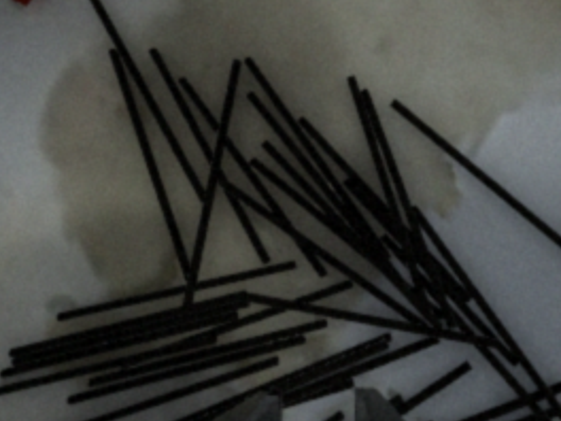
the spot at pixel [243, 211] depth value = 17.4 cm
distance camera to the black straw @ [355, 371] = 16.1 cm
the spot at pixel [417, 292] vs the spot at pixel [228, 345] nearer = the spot at pixel [417, 292]
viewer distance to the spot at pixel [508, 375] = 14.2 cm
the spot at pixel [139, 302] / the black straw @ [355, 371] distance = 10.6 cm
